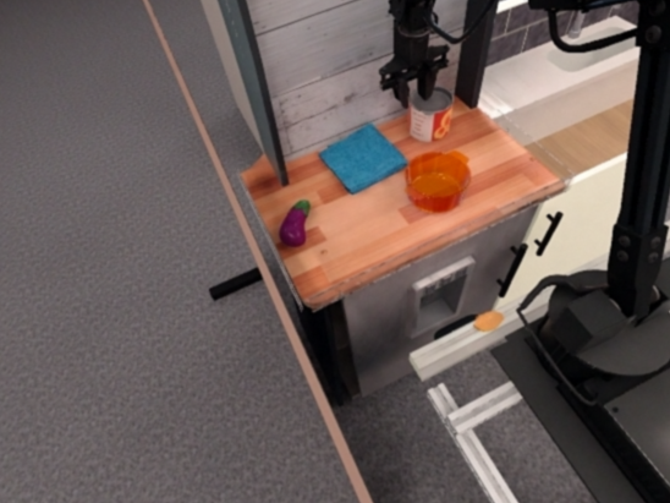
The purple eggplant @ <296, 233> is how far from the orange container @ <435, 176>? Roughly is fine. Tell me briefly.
It's about 22 cm.

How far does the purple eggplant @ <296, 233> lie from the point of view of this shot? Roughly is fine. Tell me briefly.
Somewhere near 56 cm.

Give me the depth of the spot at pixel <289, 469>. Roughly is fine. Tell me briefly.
Around 97 cm.

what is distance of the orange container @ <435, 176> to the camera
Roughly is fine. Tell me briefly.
Looks like 62 cm.

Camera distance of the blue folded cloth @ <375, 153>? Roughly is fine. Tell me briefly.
That's 65 cm.

